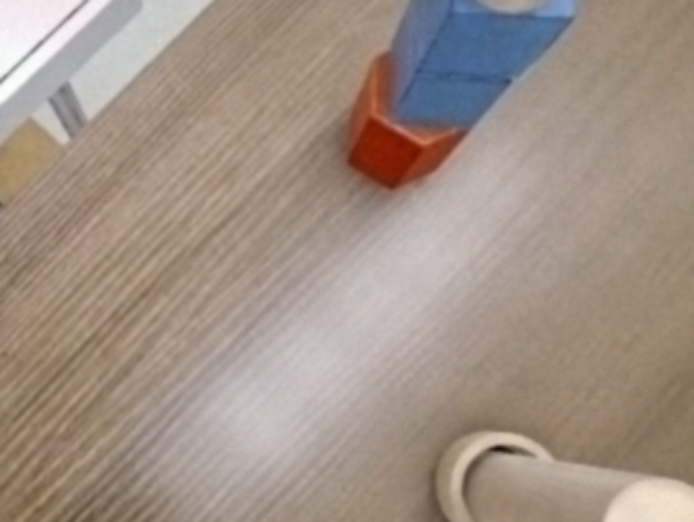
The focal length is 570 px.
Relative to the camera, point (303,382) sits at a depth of 221 mm.
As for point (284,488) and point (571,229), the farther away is point (571,229).
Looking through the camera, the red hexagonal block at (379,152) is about 227 mm away.
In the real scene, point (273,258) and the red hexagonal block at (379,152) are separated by 56 mm, point to point.
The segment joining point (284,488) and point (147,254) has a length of 107 mm.
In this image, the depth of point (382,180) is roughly 244 mm.
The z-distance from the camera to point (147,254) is 222 mm.
